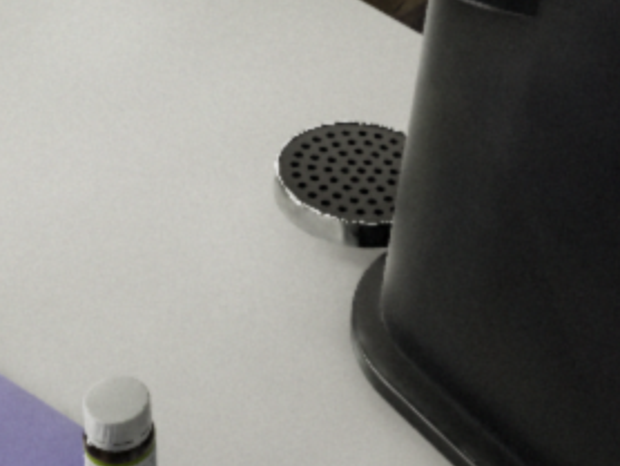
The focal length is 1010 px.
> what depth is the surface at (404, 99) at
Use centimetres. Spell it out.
sixty-five centimetres
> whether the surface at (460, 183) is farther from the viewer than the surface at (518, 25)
yes
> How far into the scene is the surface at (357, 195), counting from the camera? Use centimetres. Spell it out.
fifty-one centimetres
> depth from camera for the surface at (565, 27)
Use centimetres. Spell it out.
thirty-one centimetres
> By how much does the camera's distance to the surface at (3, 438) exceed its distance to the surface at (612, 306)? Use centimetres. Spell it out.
nine centimetres
